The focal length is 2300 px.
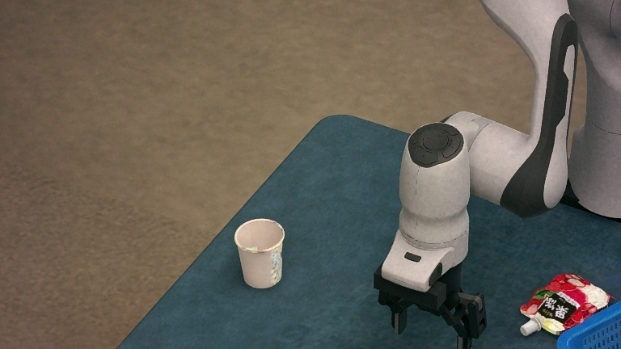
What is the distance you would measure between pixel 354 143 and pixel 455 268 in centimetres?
59.7

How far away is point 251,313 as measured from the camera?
3194 millimetres

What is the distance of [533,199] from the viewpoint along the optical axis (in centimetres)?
284.7

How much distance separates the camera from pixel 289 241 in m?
3.31

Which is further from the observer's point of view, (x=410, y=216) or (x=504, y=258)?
(x=504, y=258)

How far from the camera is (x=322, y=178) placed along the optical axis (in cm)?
342.0

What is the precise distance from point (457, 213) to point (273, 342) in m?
0.42

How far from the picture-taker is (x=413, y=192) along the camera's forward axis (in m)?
2.83

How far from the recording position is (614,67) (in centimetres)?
318.5

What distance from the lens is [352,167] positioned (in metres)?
3.44

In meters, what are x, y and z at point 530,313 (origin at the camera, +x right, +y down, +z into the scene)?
(0.303, 0.191, 3.163)

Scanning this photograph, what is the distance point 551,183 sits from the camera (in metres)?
2.85

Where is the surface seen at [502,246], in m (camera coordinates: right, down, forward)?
(0.274, 0.103, 3.286)

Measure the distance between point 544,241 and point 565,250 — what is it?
0.04 m

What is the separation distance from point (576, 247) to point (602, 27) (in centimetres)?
33.5

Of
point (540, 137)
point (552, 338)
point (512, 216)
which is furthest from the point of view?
point (512, 216)

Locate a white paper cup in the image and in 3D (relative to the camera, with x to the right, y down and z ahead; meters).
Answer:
(268, 260), at (-0.059, 0.120, 3.198)

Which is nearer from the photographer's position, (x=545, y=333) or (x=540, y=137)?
(x=540, y=137)
